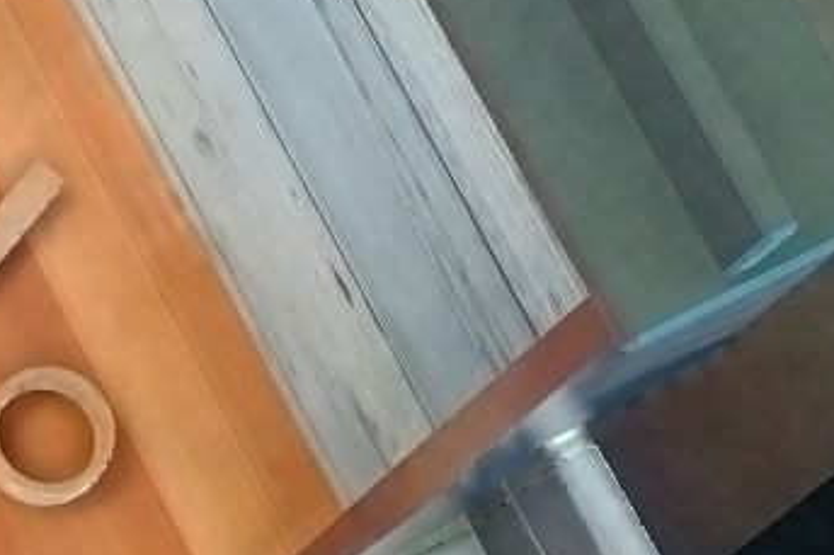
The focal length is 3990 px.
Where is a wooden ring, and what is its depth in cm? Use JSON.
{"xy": [100, 413], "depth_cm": 120.5}
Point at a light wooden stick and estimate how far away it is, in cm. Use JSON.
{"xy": [40, 178], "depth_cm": 123.1}
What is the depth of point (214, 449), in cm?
122.2
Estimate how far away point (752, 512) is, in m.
1.80
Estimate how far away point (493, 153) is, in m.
0.98
